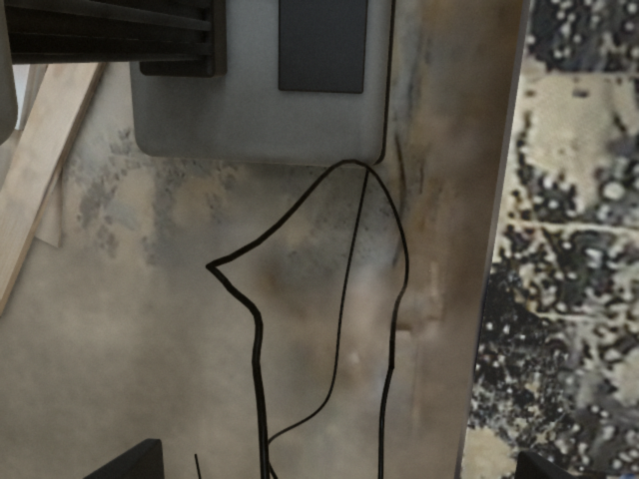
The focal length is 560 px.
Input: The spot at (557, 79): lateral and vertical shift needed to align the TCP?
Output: Lining up the fingers on the spot at (557, 79) means moving them 10.7 cm right and 6.6 cm up.
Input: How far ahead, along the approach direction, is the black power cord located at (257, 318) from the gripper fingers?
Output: In the pointing direction, the distance still to close between the jaws and the black power cord located at (257, 318) is 37.2 cm.
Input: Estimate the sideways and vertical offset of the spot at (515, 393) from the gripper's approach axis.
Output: The in-plane displacement from the gripper axis to the spot at (515, 393) amounts to 10.7 cm right and 11.0 cm down.
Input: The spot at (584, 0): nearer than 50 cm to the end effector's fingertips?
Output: yep
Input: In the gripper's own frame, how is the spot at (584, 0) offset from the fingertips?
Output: Using the gripper's own axes, the move from the fingertips to the spot at (584, 0) is 11.5 cm right, 10.1 cm up and 19.1 cm forward.
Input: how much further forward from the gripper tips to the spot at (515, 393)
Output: In the gripper's forward direction, the gap from the tips to the spot at (515, 393) measures 19.2 cm.
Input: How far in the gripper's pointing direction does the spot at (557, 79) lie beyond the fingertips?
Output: Moving straight along its axis, the tool tip reaches the level of the spot at (557, 79) after 19.2 cm.
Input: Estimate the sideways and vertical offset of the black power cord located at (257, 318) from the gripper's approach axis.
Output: The alignment correction needed for the black power cord located at (257, 318) in the tool frame is 6.8 cm left and 15.4 cm down.
